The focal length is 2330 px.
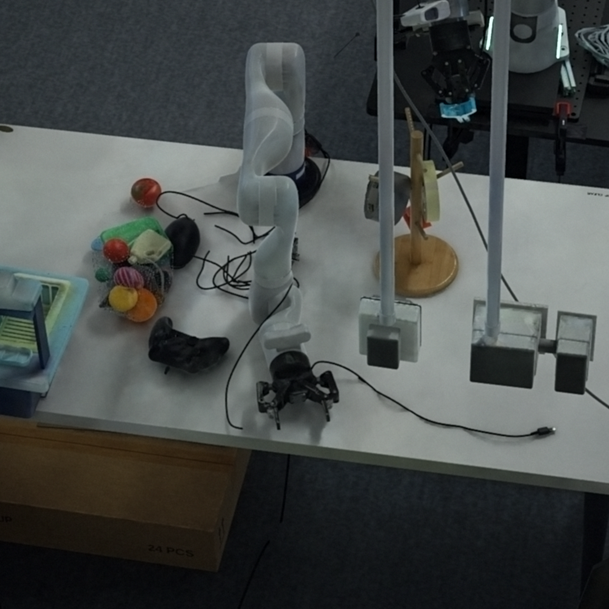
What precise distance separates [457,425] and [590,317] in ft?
1.41

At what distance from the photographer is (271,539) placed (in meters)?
5.02

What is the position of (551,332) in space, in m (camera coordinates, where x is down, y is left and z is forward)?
(0.053, -0.468, 4.414)

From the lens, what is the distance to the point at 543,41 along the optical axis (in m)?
4.83

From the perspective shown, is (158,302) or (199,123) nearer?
(158,302)

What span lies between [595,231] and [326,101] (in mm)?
1543

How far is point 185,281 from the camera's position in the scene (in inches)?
178.64

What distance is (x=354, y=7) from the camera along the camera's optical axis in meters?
6.26

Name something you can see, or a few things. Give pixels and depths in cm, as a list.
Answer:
- black game controller (175, 352): 434.2 cm
- wooden stand (419, 259): 451.9 cm
- red tomato toy (145, 186): 465.5 cm

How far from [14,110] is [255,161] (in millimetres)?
1928

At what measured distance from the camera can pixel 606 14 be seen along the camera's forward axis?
16.616 feet

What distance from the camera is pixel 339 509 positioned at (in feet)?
16.64

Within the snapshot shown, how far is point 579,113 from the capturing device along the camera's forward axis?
4.82 meters

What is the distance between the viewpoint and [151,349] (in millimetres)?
4353

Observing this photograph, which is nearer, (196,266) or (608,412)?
(608,412)

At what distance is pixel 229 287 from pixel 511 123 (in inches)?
28.74

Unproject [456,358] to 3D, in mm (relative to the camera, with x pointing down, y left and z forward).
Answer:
(102, -285, 4375)

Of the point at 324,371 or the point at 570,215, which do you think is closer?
the point at 324,371
